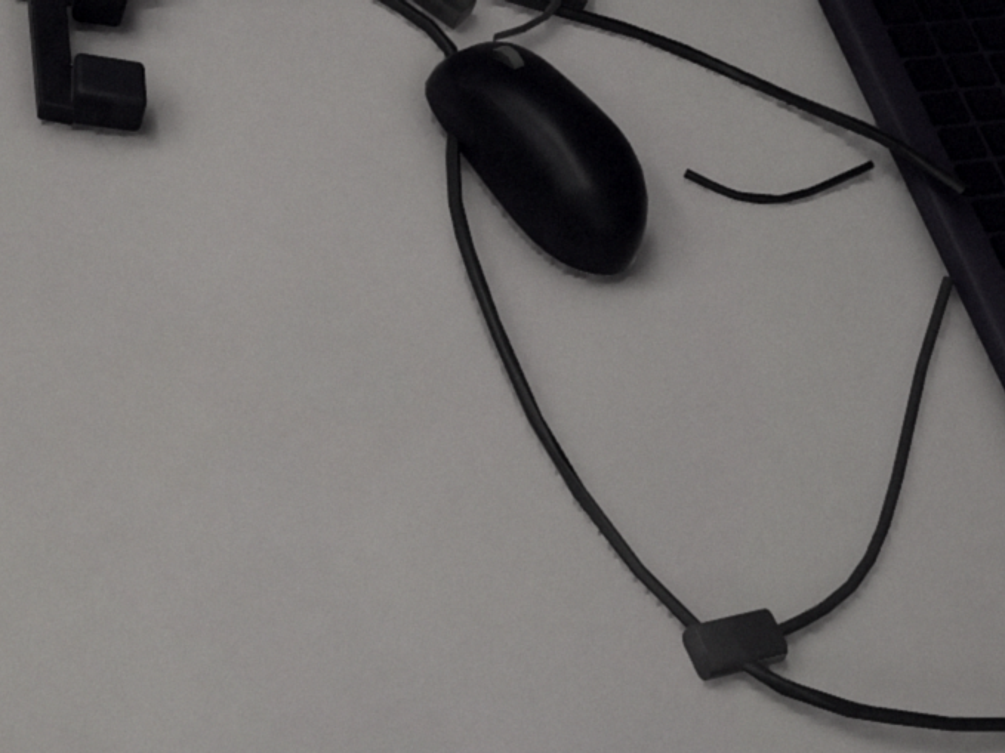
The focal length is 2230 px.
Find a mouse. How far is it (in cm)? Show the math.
Location: (546, 187)
Endpoints: (461, 49), (636, 258)
Span in pixels = √((636 − 461)² + (258 − 49)²) = 273 px
Actual span ≈ 11.2 cm
Depth = focal length × actual span / span in pixels = 2230 × 11.2 / 273 = 91.5 cm
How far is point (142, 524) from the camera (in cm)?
75.6
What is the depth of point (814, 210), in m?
0.95
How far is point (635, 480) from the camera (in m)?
0.84
